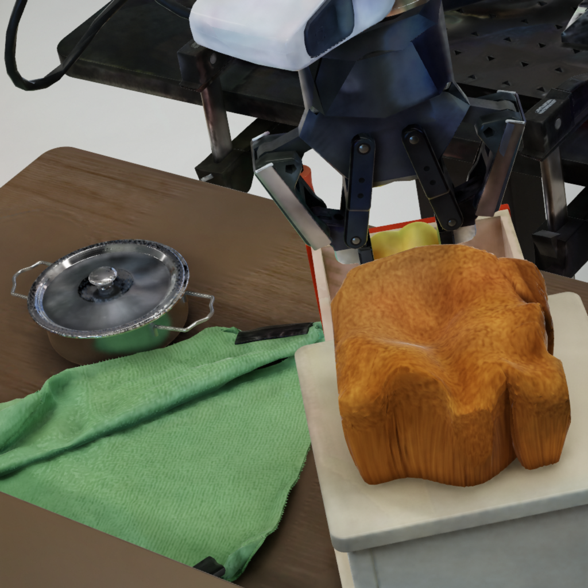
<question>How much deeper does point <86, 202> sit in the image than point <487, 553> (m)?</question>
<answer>0.44 metres</answer>
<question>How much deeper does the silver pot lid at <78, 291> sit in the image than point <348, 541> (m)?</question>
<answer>0.33 metres</answer>
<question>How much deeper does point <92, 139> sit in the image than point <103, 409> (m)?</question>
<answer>1.69 metres</answer>
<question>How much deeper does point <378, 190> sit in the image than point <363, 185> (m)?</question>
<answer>1.63 metres</answer>
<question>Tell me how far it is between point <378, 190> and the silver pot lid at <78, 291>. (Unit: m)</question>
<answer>1.43 metres</answer>
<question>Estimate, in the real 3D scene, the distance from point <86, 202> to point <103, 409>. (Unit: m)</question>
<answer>0.24 metres</answer>
